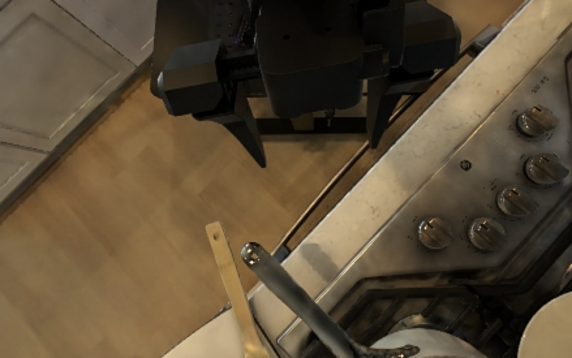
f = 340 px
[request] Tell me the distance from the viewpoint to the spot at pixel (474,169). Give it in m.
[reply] 0.50m
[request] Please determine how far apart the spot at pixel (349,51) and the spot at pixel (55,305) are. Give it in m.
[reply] 1.82m
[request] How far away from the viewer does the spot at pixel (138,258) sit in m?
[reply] 1.51m
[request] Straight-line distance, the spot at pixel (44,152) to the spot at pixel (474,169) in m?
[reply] 1.58m
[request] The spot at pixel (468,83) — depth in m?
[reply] 0.52m
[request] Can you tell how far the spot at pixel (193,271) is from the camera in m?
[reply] 1.48m
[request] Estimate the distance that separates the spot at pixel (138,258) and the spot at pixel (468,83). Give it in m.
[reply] 1.44m
